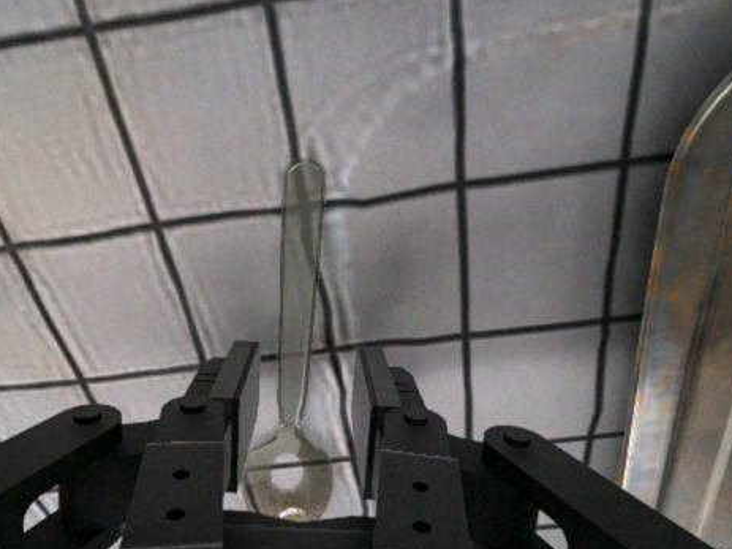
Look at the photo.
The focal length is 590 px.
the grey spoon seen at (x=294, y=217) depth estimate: 14.4 cm
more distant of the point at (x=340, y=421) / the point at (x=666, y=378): the point at (x=340, y=421)
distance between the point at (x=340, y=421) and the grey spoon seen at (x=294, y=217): 7.5 cm
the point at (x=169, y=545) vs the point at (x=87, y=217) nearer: the point at (x=169, y=545)
